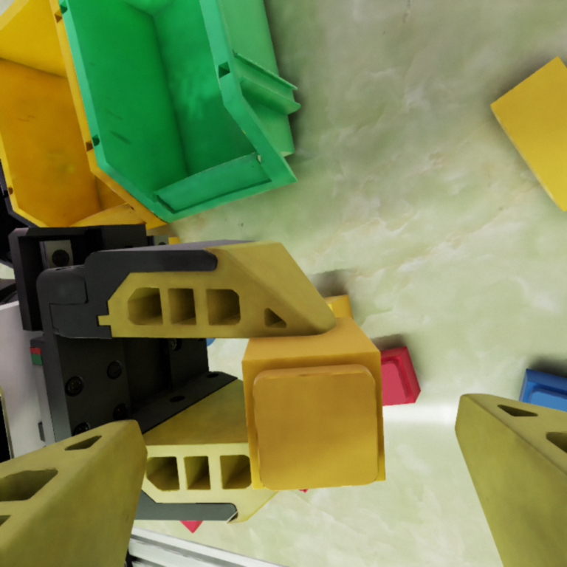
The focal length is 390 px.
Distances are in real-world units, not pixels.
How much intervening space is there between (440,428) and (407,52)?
237 millimetres

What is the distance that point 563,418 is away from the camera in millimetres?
75

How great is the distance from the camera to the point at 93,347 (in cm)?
13.0

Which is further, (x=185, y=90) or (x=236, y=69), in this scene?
(x=185, y=90)

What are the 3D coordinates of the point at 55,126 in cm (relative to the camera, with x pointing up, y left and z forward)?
(14.5, 21.1, 35.8)

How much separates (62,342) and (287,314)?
0.07 m

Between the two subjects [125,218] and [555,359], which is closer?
[555,359]

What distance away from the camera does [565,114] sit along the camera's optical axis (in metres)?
0.18

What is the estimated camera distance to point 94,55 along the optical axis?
0.863 ft

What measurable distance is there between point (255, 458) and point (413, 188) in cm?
20.1

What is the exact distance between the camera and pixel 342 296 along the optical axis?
269 millimetres

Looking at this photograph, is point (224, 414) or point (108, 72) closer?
point (224, 414)

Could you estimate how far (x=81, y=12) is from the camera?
0.26 meters

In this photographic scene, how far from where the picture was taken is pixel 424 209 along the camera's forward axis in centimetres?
23.9

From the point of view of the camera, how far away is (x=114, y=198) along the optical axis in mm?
374

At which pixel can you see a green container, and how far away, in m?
(159, 106), 0.307 m

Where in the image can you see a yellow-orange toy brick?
(295, 389)

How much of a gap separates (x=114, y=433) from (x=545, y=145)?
0.21m

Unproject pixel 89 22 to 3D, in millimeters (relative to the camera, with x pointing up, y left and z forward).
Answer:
(178, 132, 264)
